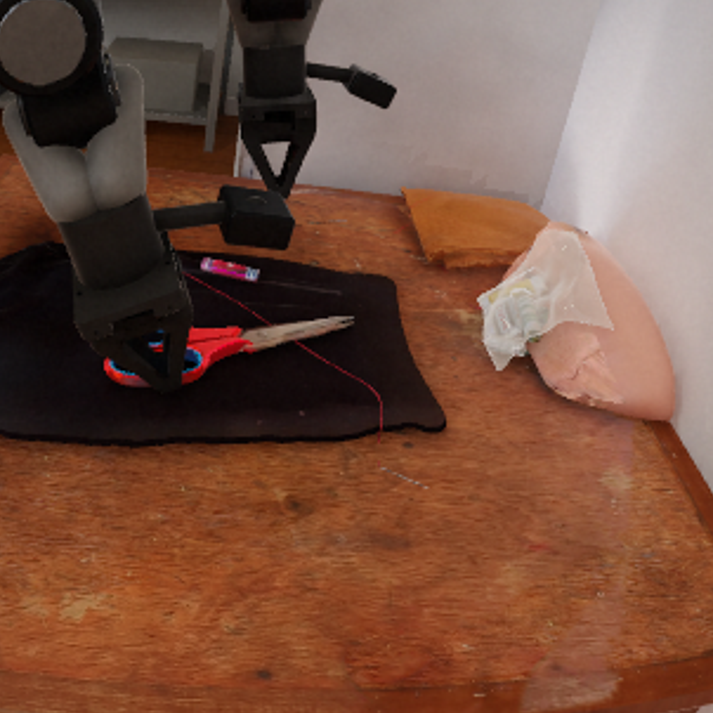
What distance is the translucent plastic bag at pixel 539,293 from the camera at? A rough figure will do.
Maybe 24 in.
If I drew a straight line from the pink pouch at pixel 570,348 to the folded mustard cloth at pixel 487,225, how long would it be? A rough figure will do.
About 9 in.
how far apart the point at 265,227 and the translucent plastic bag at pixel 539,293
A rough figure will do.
10 in or so.
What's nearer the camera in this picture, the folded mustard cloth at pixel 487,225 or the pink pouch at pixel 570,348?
The pink pouch is closer to the camera.
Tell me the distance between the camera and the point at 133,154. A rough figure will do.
It's roughly 16 in from the lens.
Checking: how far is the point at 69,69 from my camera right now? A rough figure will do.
It's about 14 in away.
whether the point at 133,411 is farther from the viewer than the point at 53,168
Yes
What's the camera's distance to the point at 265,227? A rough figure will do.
Roughly 18 in.
